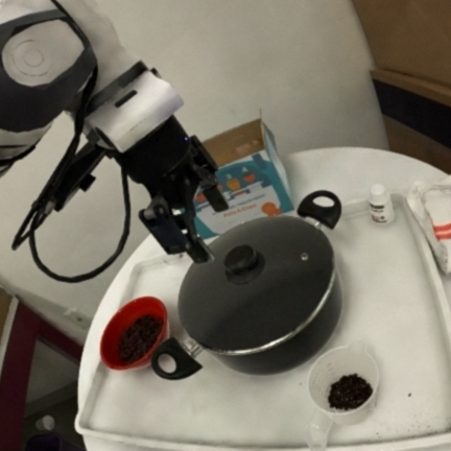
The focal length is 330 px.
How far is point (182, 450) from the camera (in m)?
0.429
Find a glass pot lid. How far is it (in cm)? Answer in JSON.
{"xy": [214, 309], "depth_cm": 44.2}
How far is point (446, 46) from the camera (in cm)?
53.5
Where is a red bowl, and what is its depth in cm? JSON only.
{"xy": [124, 319], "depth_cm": 68.0}
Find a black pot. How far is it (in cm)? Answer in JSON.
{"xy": [270, 363], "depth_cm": 40.8}
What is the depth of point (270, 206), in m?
0.683
